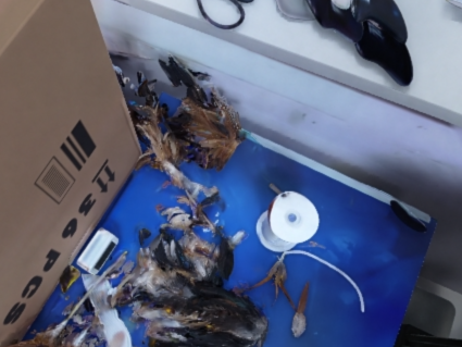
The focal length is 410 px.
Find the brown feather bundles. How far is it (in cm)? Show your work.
Pixel: (204, 126)
Endpoints: (168, 56), (223, 166)
Size in pixels = √((223 − 168)² + (166 − 56)²) = 123 px
Real size ≈ 28.9 cm
Depth = focal length × real size / size in pixels = 410 × 28.9 / 123 = 96.3 cm
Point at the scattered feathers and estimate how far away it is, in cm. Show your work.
Pixel: (151, 271)
Endpoints: (139, 251), (176, 298)
Size in pixels = √((176 − 139)² + (298 − 251)²) = 60 px
Real size ≈ 12.4 cm
Depth = focal length × real size / size in pixels = 410 × 12.4 / 60 = 84.7 cm
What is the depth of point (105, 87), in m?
0.620
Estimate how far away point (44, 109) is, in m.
0.505
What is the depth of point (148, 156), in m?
0.902
